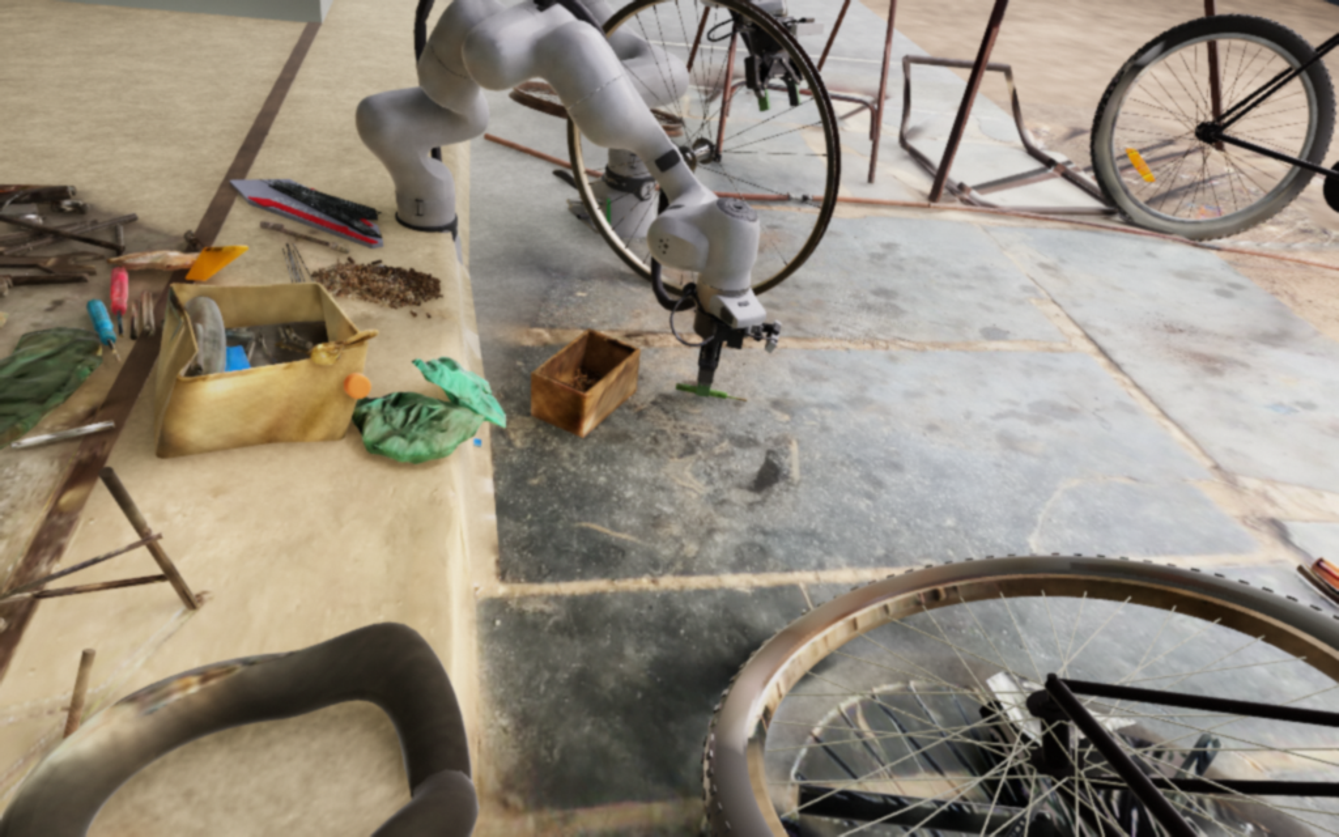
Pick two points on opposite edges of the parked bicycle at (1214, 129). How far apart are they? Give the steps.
Physical size ~ 59.7 cm
Opposite edges: (1214, 14), (1214, 239)
Apparent size = 239 - 14 = 225 px
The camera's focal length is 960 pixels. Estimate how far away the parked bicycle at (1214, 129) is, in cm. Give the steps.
Depth = focal length * physical size / apparent size = 960 * 59.7 / 225 = 254.7 cm
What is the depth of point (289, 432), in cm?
126.0
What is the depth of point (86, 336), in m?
1.356
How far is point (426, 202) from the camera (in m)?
1.806
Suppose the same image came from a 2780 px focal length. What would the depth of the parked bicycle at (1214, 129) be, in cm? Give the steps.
Depth = focal length * physical size / apparent size = 2780 * 59.7 / 225 = 737.6 cm
